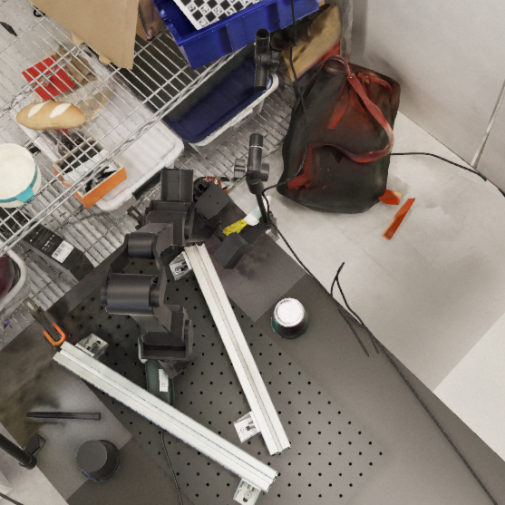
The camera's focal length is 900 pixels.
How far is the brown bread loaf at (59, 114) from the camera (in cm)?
189.3
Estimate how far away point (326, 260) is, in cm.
254.9
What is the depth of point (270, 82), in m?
2.393
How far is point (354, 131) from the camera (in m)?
2.488
